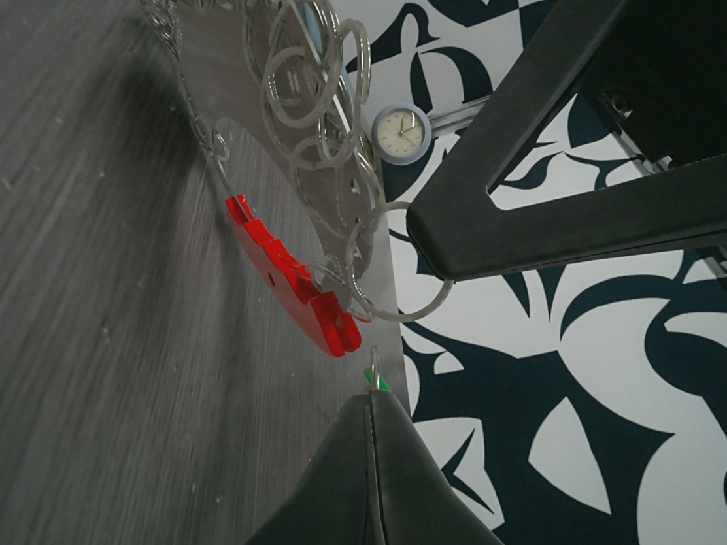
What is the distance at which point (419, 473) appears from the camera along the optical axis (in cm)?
5.6

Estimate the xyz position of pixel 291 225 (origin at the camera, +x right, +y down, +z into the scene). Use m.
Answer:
(-0.048, -0.032, 0.321)

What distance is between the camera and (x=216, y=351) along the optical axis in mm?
196

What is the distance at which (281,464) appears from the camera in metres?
0.221

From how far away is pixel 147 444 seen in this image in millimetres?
148

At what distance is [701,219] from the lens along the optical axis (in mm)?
72

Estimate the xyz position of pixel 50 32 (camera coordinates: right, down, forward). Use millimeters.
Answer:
(-101, -78, 156)

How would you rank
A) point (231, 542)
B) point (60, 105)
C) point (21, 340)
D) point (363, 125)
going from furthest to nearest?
1. point (363, 125)
2. point (231, 542)
3. point (60, 105)
4. point (21, 340)

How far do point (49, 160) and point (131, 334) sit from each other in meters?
0.057

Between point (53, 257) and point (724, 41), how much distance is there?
15.9cm

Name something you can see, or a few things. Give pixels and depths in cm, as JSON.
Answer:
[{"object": "green key tag", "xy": [371, 371], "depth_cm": 8.7}]

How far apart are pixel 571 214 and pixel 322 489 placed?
0.057m

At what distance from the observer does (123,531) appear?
131 mm

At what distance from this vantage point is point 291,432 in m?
0.239

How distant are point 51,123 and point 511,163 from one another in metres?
0.137

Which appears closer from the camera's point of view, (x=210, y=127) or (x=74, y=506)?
(x=74, y=506)

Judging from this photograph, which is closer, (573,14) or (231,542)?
(573,14)

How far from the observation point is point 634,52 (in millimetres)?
97
